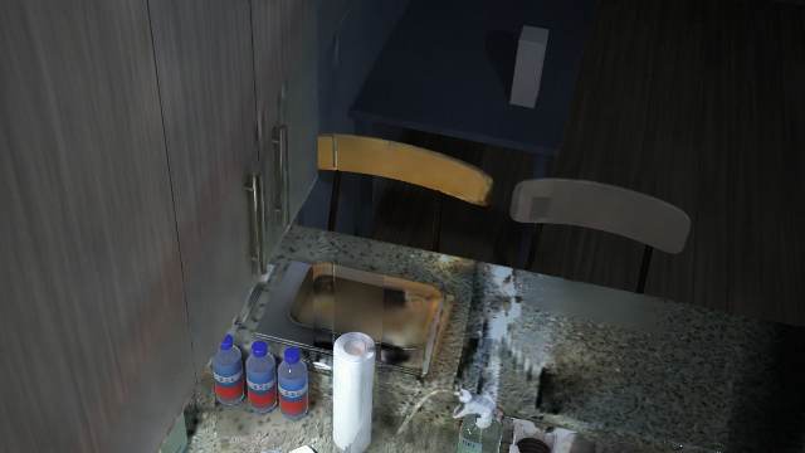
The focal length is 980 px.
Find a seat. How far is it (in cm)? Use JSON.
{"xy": [632, 223], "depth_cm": 235.9}
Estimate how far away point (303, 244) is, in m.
2.248
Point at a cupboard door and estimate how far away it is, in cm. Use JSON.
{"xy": [206, 126], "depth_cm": 116.2}
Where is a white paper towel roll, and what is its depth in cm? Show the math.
Location: (347, 379)
Edge pixels: (333, 392), (373, 392)
Apparent size = 373 - 333 = 40 px
Real size ≈ 7.6 cm
Depth = focal length · real size / apparent size = 980 · 7.6 / 40 = 186.2 cm
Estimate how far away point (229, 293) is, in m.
1.369
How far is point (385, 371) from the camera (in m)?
1.969
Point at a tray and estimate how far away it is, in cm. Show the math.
Location: (371, 293)
Edge pixels: (298, 289), (433, 320)
Apparent size = √((433 - 298)² + (320 - 289)²) = 139 px
Real size ≈ 29.7 cm
Depth = focal length · real size / apparent size = 980 · 29.7 / 139 = 209.4 cm
